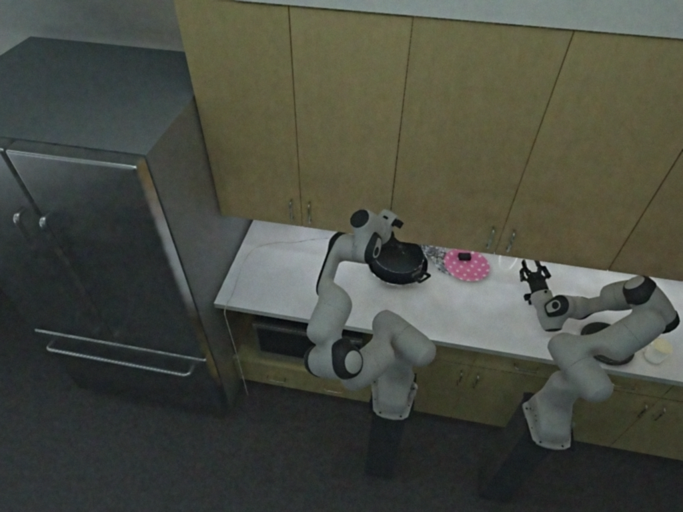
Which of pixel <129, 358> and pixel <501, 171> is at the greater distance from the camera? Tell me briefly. Probably pixel <129, 358>.
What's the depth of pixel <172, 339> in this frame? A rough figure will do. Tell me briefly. 2.2 metres from the camera.
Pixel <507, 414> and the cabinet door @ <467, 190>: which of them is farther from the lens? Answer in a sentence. My answer is pixel <507, 414>.
